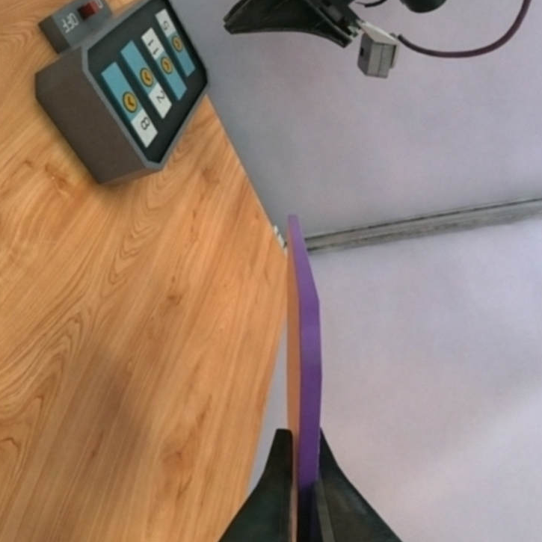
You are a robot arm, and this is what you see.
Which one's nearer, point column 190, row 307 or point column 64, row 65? point column 64, row 65
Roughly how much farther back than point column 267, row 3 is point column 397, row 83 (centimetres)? 23.6
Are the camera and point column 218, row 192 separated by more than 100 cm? No.
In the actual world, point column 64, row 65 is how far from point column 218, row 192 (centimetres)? 31.1
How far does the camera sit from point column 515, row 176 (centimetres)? 71.3
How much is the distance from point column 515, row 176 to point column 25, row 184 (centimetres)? 70.9
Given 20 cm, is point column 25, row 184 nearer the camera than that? No.
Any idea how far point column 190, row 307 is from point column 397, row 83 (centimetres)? 44.2
